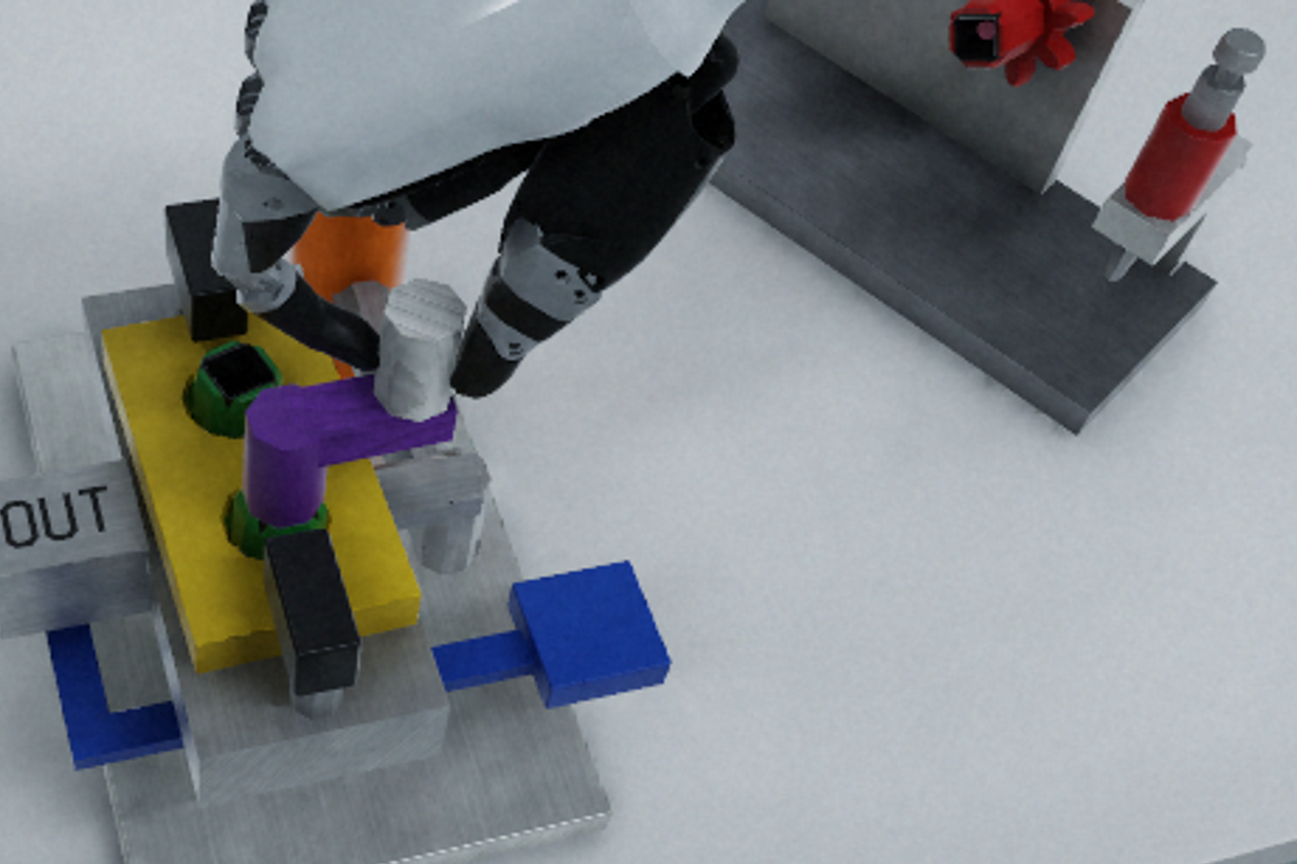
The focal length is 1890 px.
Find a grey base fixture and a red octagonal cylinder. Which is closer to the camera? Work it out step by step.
Grey base fixture: at (319, 764), depth ≈ 47.8 cm
Red octagonal cylinder: at (1166, 178), depth ≈ 60.6 cm
Depths: 47.8 < 60.6
Answer: grey base fixture
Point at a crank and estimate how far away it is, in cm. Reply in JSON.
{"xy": [313, 432], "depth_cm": 44.4}
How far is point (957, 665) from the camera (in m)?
0.603
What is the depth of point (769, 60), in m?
0.738
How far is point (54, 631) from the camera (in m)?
0.516
